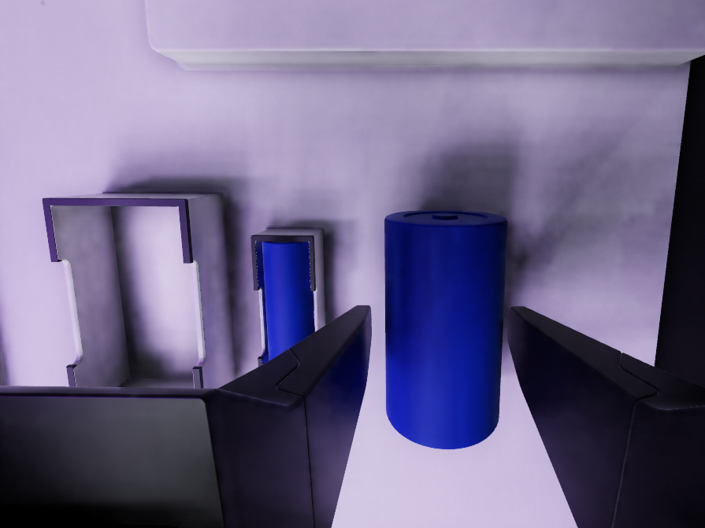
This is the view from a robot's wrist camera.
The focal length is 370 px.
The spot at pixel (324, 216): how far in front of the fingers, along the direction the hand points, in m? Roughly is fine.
roughly 0.02 m
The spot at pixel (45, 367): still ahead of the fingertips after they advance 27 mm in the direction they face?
nope
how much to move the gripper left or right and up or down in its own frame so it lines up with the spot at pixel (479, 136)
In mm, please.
12 mm right / 53 mm up
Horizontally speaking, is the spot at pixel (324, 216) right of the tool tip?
nope
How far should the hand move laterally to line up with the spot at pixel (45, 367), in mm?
134 mm left
